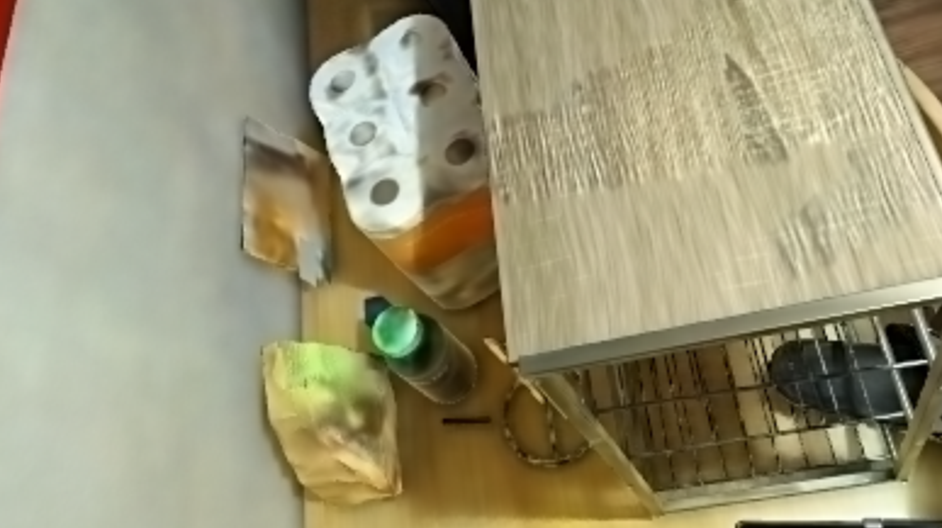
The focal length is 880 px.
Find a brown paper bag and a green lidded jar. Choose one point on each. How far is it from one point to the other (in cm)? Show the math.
Brown paper bag: pixel (344, 439), depth ≈ 113.4 cm
Green lidded jar: pixel (415, 339), depth ≈ 112.8 cm
Gap across the image ≈ 15.9 cm
Depth gap = 113.4 - 112.8 = 0.6 cm
Straight-line distance = √(gap across the image² + depth gap²) = √(15.9² + 0.6²) = 15.9 cm
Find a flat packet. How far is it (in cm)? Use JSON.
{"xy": [276, 176], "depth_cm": 143.2}
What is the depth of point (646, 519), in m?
1.106
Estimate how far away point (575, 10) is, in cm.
75.4
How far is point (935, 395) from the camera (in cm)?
72.2
